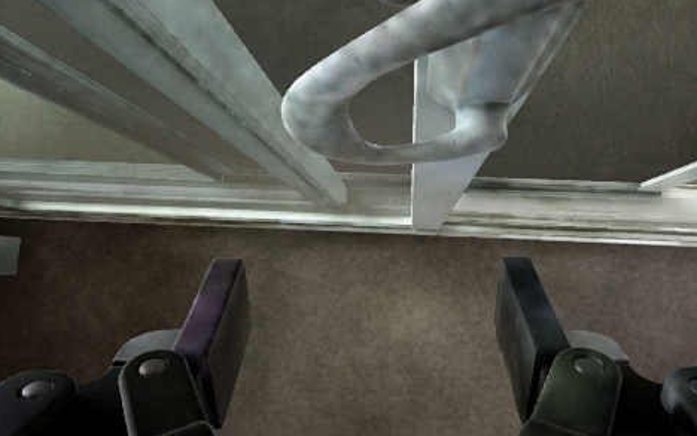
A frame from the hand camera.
[request] Range to pixel (580, 284)?
[reply] Approximately 115.8 centimetres.
[request] nearer the camera? pixel (508, 95) or pixel (486, 197)
[reply] Pixel (508, 95).
[request] how far apart pixel (508, 95) and pixel (580, 284)
[reply] Approximately 102.3 centimetres.
